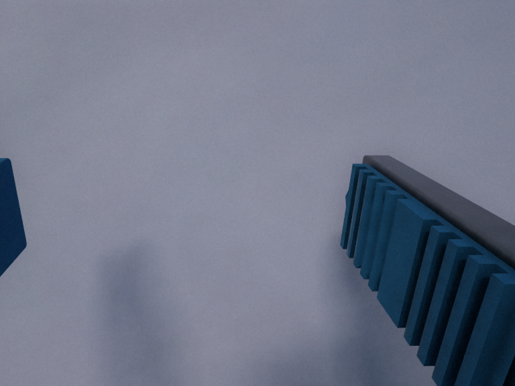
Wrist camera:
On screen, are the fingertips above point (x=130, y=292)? Yes
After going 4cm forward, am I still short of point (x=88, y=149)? Yes
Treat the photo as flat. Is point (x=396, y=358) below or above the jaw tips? Below
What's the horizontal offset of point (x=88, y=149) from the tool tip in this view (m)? Left 0.042m
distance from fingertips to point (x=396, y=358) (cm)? 8.8cm
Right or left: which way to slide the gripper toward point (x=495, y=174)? Right
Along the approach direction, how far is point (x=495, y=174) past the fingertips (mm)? 33mm
